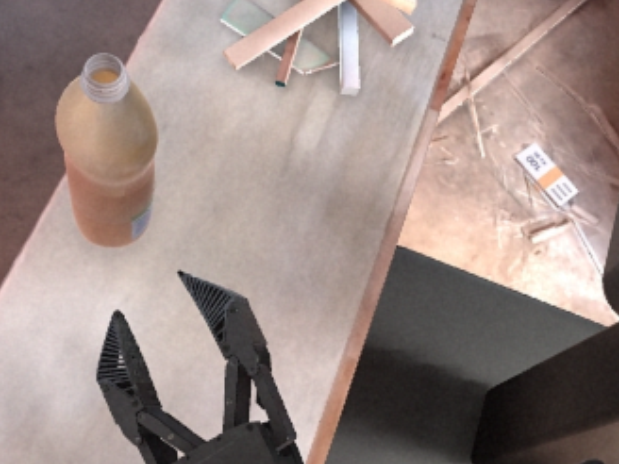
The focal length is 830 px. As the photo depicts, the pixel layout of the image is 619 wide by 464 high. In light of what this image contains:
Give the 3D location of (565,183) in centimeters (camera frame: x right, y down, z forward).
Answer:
(67.8, -12.8, 216.9)

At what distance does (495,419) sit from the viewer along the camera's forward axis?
4.799 ft

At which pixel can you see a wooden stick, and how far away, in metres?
(265, 38), 1.010 metres

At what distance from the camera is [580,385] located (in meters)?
1.161

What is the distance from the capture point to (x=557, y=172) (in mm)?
2177

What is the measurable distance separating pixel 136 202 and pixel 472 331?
0.976 metres

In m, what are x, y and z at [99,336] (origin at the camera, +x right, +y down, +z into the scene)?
(-0.220, 0.109, 0.879)

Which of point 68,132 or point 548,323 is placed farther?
point 548,323

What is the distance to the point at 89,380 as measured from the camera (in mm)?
862

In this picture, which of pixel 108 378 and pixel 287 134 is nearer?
pixel 108 378

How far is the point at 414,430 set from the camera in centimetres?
152.2

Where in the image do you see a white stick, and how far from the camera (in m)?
[348,61], 1.040 m

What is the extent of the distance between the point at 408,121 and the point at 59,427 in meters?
0.543

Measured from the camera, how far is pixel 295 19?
40.27 inches

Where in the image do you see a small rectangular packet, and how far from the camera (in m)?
(563, 189), 2.162 m

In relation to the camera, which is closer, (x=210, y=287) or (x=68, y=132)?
(x=210, y=287)

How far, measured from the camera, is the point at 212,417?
0.871 meters

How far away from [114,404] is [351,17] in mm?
653

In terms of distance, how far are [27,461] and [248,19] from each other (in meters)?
0.577

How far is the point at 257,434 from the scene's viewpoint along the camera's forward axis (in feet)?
1.754
